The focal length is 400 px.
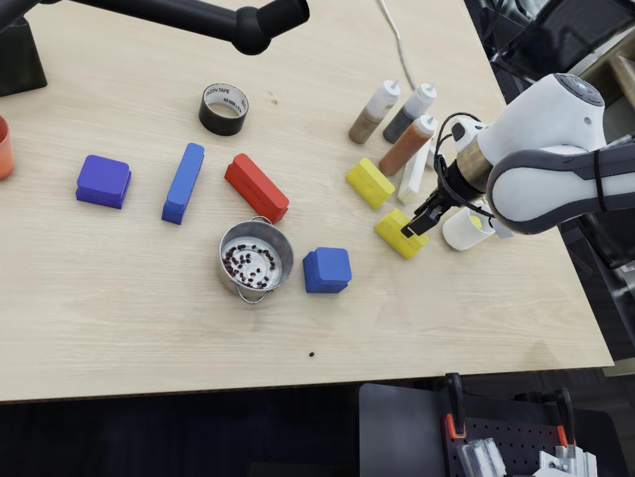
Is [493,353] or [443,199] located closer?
[443,199]

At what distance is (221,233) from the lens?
684 millimetres

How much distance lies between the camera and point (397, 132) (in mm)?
932

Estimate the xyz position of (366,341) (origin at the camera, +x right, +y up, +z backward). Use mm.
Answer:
(86, -180, -700)

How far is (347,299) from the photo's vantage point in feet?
2.372

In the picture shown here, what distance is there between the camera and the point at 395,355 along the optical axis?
27.97 inches

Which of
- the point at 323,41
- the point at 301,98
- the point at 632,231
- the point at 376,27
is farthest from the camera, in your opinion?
the point at 632,231

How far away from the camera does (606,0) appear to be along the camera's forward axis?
68.59 inches

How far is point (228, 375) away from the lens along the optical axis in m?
0.586

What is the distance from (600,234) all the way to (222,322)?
1694 millimetres

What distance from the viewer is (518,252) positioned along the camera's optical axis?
38.23 inches

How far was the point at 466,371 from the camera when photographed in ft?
2.475

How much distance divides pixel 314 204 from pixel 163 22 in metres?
0.568

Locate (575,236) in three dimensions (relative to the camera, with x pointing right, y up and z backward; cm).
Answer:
(127.1, 0.8, -198.4)

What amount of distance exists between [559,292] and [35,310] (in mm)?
1042

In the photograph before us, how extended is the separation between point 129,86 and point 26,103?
0.167 meters

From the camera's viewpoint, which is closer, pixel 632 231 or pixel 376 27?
pixel 376 27
